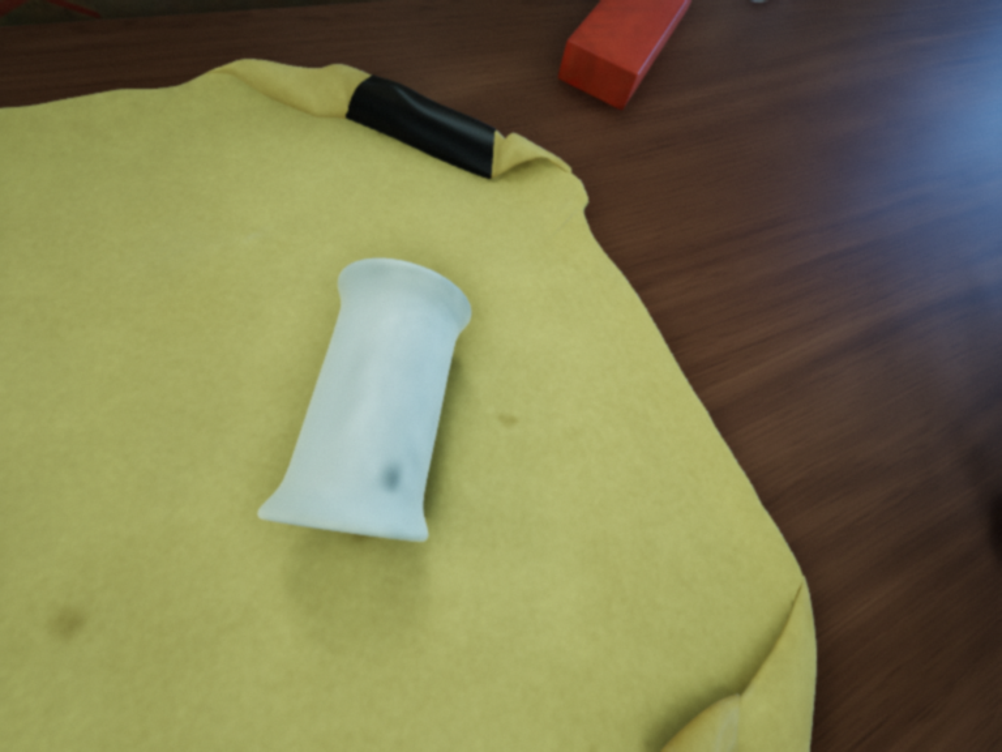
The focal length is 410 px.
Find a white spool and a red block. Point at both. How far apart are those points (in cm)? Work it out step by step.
White spool: pixel (363, 456), depth: about 6.7 cm
Red block: pixel (629, 34), depth: about 15.1 cm
Offset across the image: about 15.6 cm
Depth offset = 15.1 - 6.7 = 8.4 cm
Straight-line distance = sqrt(offset across the image^2 + depth offset^2) = sqrt(15.6^2 + 8.4^2) = 17.7 cm
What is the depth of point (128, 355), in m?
0.093
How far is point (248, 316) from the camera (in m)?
0.101
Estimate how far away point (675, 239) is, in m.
0.134
